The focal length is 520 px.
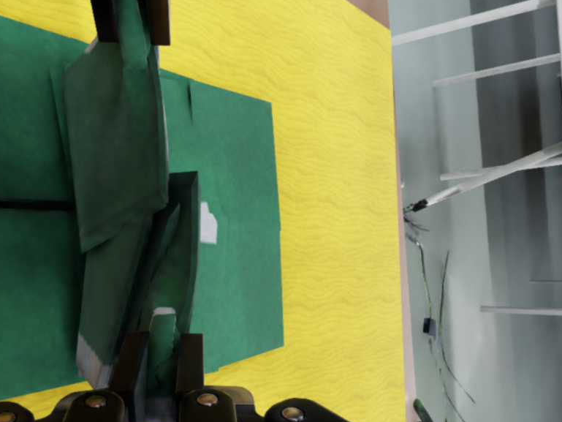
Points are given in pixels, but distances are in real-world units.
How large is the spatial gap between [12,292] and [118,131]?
83 mm

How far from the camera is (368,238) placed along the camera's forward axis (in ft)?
1.56

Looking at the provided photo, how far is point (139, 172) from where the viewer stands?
18.2 cm

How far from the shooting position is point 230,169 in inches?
11.97

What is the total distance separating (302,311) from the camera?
0.39 m

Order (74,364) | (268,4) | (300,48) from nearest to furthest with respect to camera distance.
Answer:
1. (74,364)
2. (268,4)
3. (300,48)

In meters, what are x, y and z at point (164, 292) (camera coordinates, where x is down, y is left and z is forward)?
(0.027, 0.039, 0.169)

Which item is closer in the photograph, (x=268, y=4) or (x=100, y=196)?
(x=100, y=196)

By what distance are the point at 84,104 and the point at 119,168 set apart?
4.1 centimetres

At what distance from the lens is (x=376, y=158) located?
0.50 m

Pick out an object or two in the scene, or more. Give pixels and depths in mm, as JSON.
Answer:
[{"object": "polo shirt", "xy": [77, 148], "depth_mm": 211}]

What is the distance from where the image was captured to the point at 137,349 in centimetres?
14.1

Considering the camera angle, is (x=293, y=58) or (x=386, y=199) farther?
(x=386, y=199)

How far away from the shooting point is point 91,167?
0.20 meters

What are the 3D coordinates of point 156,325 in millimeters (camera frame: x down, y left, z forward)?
(35, 37, 152)

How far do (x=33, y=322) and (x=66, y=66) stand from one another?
11.5 cm

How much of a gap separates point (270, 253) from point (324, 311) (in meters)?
0.10

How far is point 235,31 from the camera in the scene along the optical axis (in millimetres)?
351
